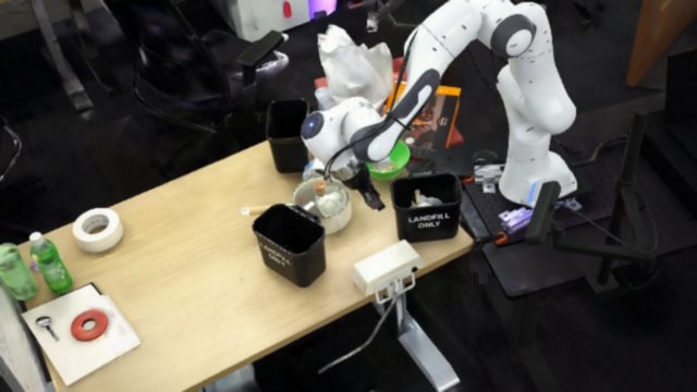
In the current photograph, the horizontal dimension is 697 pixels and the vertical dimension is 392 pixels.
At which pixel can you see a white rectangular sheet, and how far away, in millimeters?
[75, 353], 2078 millimeters

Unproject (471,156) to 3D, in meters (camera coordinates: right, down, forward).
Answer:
(0.388, -0.126, 2.529)

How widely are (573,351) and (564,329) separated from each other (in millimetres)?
95

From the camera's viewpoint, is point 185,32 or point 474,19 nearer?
point 474,19

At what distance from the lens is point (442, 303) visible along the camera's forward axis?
3020mm

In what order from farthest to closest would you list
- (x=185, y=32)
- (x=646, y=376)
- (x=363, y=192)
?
(x=185, y=32) > (x=646, y=376) > (x=363, y=192)

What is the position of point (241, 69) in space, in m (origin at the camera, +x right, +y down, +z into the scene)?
(-0.473, -0.559, 3.523)

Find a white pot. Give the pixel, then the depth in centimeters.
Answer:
(340, 218), 227.9 centimeters

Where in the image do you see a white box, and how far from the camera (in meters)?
(377, 280), 2.122 meters

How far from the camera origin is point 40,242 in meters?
2.108

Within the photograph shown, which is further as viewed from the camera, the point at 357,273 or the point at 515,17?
the point at 357,273

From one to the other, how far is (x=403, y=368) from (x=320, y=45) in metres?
1.191

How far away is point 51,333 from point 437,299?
1.446 m

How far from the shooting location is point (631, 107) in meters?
2.633

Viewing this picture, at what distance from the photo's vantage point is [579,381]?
274.4cm

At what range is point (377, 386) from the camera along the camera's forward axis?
9.157 feet

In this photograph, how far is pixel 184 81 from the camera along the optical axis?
321.9 cm

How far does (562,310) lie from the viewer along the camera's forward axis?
9.695ft

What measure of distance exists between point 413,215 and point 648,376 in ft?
3.875

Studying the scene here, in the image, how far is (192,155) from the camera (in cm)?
374.0

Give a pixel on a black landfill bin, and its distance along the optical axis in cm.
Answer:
[415, 222], 217.6 cm
